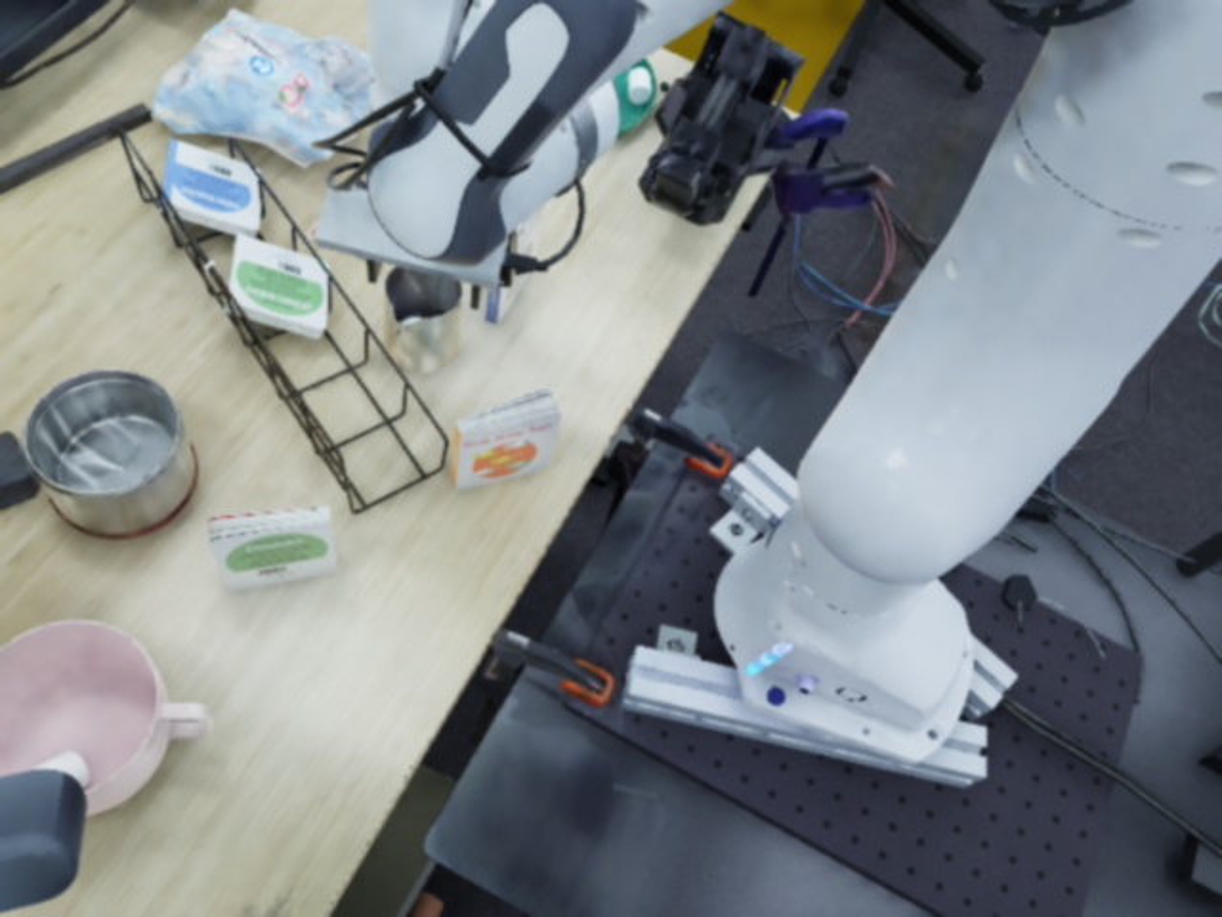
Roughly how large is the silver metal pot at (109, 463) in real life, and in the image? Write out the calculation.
Physical span ~ 13.9 cm
Edge pixels: (74, 376), (152, 532)
Apparent span = sqrt((152 - 74)**2 + (532 - 376)**2) = 174 px
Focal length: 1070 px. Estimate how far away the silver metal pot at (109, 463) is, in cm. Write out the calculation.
Depth = focal length * physical span / apparent span = 1070 * 13.9 / 174 = 85.5 cm
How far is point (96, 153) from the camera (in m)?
1.070
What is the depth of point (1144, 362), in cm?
220.9
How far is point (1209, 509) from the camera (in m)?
2.050
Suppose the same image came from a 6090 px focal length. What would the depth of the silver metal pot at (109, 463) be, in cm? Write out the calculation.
Depth = focal length * physical span / apparent span = 6090 * 13.9 / 174 = 486.5 cm
